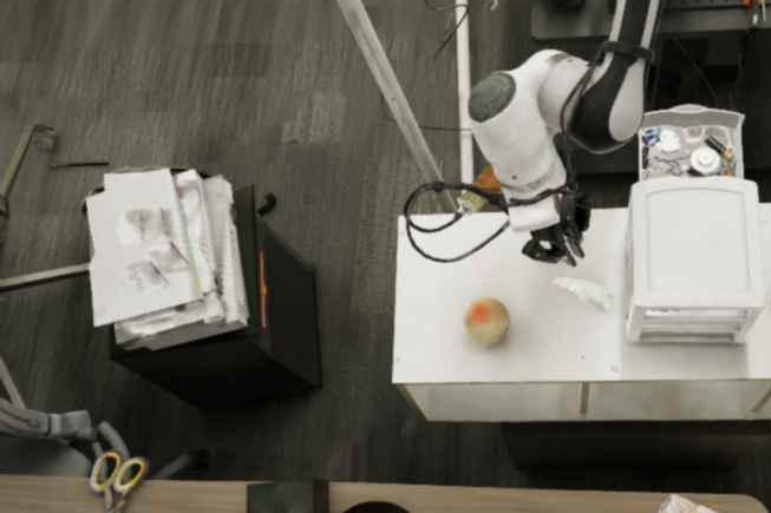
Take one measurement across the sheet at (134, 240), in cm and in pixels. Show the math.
Physical size: about 20.8 cm
Edge pixels: (89, 253), (191, 226)
Size in the image = sqrt((191 - 89)^2 + (253 - 226)^2) = 106 px
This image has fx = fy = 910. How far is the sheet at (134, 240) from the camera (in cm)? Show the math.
Distance from the camera = focal length * physical size / size in the image = 910 * 20.8 / 106 = 178.6 cm
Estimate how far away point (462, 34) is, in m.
2.583
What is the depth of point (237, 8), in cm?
275.8
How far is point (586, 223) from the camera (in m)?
1.349
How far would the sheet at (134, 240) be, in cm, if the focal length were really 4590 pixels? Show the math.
Distance from the camera = focal length * physical size / size in the image = 4590 * 20.8 / 106 = 900.7 cm
